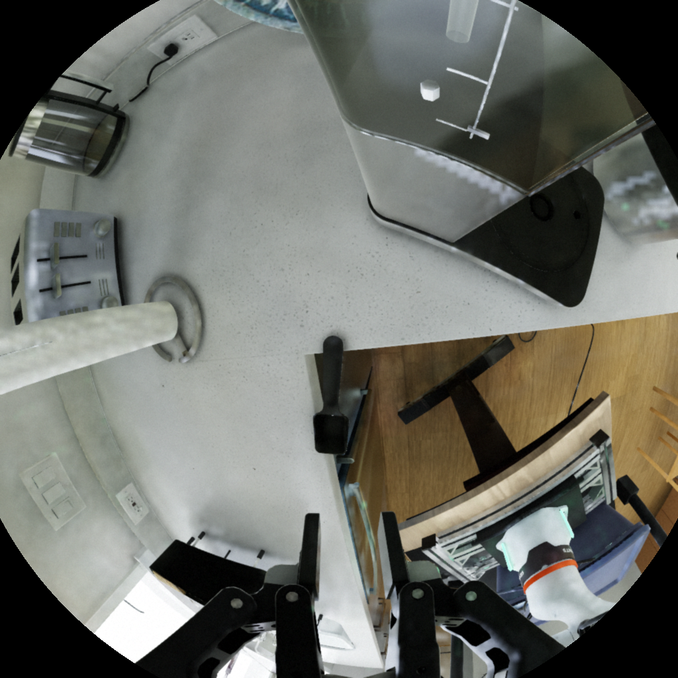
The actual distance between the spot at (300, 577) and the grey ring seen at (195, 343) is close to 34.9 cm.
The actual distance between the black utensil seen at (326, 432) and the kettle seen at (98, 160) is close to 68.5 cm.
The actual distance between the spot at (554, 405) and the spot at (552, 377) is close to 18.2 cm.
